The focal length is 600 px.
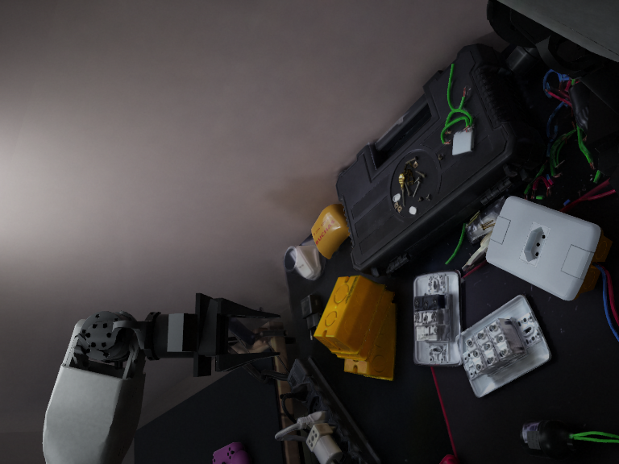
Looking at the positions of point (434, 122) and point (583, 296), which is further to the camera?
point (434, 122)

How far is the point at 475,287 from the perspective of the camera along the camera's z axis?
738 mm

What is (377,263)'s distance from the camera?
83.0cm

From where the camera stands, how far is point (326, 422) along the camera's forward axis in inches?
35.98

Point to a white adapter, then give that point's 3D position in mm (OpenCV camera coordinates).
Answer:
[326,444], at (25, 302, 852)

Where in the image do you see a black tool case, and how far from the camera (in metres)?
[363, 204], 0.862 metres

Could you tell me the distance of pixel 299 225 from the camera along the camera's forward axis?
1.07 m

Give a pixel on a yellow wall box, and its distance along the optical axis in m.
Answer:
(339, 336), 0.807 m

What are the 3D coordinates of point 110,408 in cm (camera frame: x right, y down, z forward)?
(-24.2, 21.5, 72.8)

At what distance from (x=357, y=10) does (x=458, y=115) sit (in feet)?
0.57

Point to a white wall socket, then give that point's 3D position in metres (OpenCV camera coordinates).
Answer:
(542,234), at (0.239, 0.002, 0.616)

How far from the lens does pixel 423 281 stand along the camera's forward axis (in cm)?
81.4

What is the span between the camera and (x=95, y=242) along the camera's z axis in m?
1.00

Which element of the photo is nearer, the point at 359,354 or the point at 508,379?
the point at 508,379

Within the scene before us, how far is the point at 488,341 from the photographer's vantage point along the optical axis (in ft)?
2.22

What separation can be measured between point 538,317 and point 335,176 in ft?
1.33

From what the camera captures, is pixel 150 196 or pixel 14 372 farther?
pixel 14 372

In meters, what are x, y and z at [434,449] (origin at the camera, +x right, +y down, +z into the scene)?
(0.159, 0.276, 0.762)

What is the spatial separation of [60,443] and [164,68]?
46.9 centimetres

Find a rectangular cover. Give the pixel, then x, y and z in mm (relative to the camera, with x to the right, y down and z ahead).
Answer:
(497, 229), at (205, -2, 653)

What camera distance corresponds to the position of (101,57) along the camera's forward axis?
671 mm

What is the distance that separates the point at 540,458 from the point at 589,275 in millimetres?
204
